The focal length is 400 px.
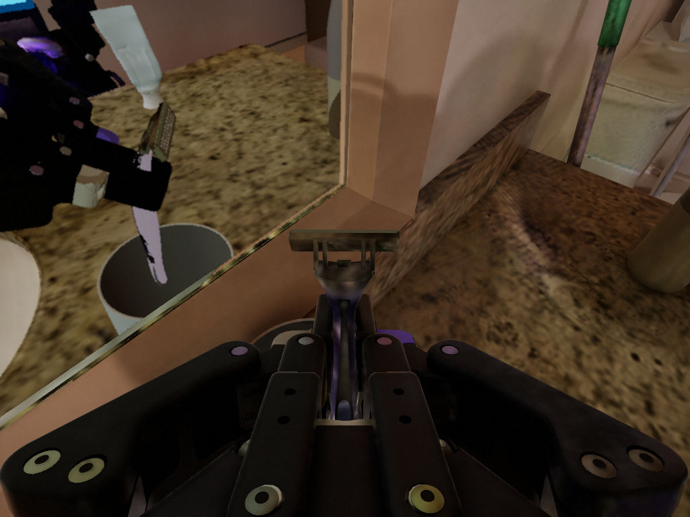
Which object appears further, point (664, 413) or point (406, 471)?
point (664, 413)

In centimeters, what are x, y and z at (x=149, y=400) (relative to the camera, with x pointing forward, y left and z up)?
(9.1, 4.5, -3.3)

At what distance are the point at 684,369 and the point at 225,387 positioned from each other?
379mm

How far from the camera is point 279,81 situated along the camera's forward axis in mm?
160

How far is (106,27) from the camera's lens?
0.10 metres

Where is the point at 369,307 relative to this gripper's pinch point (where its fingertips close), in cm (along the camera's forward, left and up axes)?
(-1.8, -0.9, 0.6)

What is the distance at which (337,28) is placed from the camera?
0.559ft

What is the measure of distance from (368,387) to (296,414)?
0.02 m

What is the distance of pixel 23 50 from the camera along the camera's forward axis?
0.09 m

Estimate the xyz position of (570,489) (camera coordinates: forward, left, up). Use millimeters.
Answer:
(72, -41, -42)

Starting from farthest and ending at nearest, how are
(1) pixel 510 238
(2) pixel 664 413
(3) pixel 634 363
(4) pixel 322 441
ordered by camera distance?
(1) pixel 510 238
(3) pixel 634 363
(2) pixel 664 413
(4) pixel 322 441

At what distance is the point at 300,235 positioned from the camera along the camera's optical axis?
0.14 m

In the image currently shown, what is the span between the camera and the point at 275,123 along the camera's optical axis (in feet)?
0.56

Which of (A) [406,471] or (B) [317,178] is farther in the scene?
(B) [317,178]

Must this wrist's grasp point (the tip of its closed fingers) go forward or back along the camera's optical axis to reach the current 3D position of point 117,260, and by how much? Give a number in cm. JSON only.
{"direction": "back", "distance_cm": 2.1}

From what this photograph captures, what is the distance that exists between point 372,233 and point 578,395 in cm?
26.2

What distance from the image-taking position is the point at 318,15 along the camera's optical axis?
0.520 ft

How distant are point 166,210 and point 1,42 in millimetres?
67

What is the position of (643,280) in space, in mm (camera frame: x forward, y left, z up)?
(379, -285, -21)

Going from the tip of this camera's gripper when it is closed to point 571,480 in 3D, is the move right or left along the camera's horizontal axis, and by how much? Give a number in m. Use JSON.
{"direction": "right", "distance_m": 0.041}

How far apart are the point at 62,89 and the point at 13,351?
0.282 ft

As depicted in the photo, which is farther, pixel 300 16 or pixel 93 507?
pixel 300 16

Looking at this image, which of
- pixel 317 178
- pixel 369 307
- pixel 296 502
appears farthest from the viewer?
pixel 317 178

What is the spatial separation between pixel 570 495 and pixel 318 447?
48 millimetres

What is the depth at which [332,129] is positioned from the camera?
0.20 m

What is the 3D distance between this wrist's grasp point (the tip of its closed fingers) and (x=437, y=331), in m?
0.20

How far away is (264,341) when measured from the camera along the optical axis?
0.700ft
